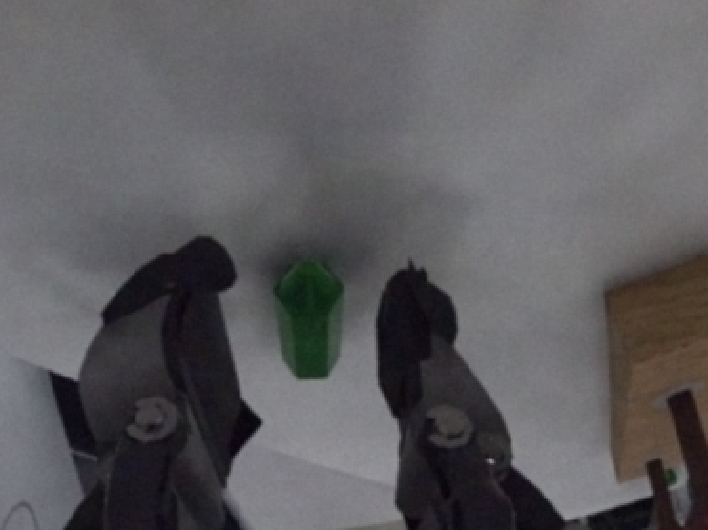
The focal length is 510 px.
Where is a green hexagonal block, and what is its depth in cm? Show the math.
Location: (306, 332)
Edge pixels: (277, 319), (341, 319)
Span in the image = 341 − 277 = 64 px
Real span ≈ 1.7 cm
Depth = focal length × real span / span in the image = 510 × 1.7 / 64 = 13.5 cm
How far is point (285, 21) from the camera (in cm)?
7.5
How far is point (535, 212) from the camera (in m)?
0.12
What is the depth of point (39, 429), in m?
0.39
